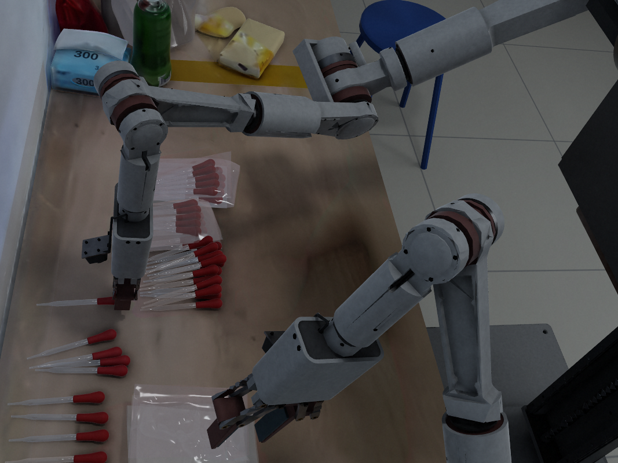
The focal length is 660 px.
Q: Need to know if the surface at (x=341, y=167) is further from the camera than the red dropper at (x=200, y=272). True or false?
A: True
Q: Could you estimate how far the surface at (x=154, y=102) is from the camera?
A: The range from the camera to the surface at (x=154, y=102) is 68.4 cm.
Q: dist the red dropper at (x=200, y=272) to the surface at (x=368, y=378)?
A: The vector from the red dropper at (x=200, y=272) to the surface at (x=368, y=378) has a length of 28.7 cm.
Q: How far off is the surface at (x=154, y=102) from the surface at (x=341, y=167)?
A: The real-world distance between the surface at (x=341, y=167) and the surface at (x=154, y=102) is approximately 55.1 cm.
Q: Are the camera and the surface at (x=347, y=234) separated by more than 200 cm? True or false?
A: False
